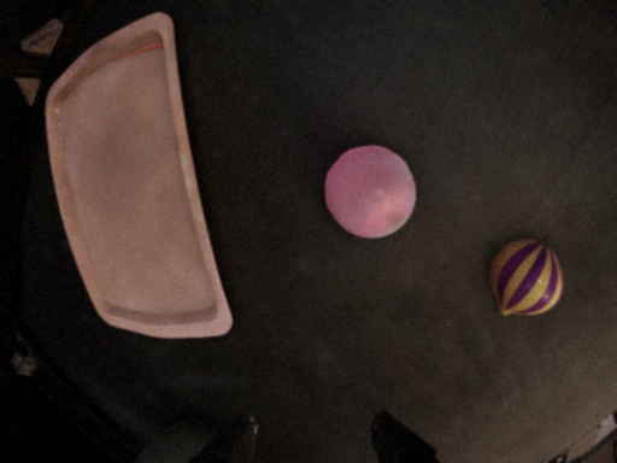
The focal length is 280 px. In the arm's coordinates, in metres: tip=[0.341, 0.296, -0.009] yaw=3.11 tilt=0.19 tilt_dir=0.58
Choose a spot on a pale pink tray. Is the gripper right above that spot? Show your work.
Pale pink tray: pixel (123, 164)
Going straight down, the gripper lands at: (331, 320)
Error right in the picture ≈ -0.140 m
Error up in the picture ≈ 0.100 m
Picture right, in the arm's axes = (cos(yaw), sin(yaw)) = (cos(3.11), sin(3.11)) = (-1.000, 0.032)
Picture up, in the arm's axes = (-sin(yaw), cos(yaw)) = (-0.032, -1.000)
Move = error right * picture right + error up * picture up = -0.140 * (-1.000, 0.032) + 0.100 * (-0.032, -1.000) = (0.137, -0.104) m
Goal = tip + move = (0.341, 0.296) + (0.137, -0.104) = (0.478, 0.192) m
Length of the move = sqrt(0.137^2 + (-0.104)^2) = 0.172 m
Lined up (within 0.02 m)? 0.172 >= 0.02, so no
